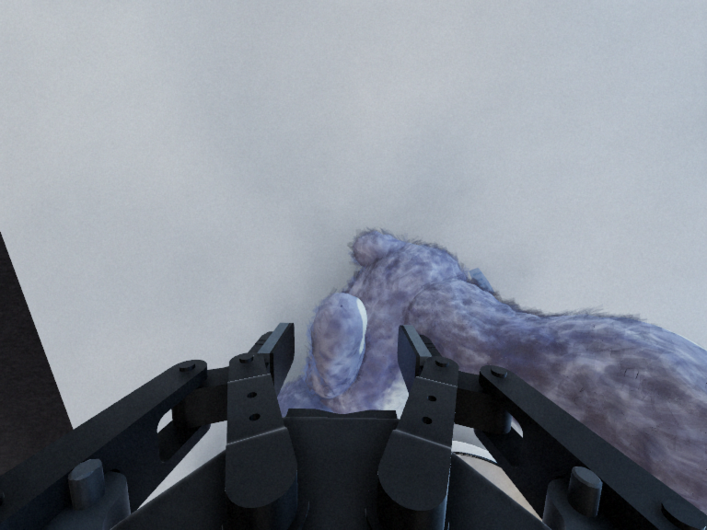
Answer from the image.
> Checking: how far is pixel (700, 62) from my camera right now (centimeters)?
About 21.0 cm.
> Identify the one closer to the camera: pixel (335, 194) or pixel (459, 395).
Pixel (459, 395) is closer to the camera.
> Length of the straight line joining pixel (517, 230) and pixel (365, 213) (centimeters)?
About 13.7 cm.
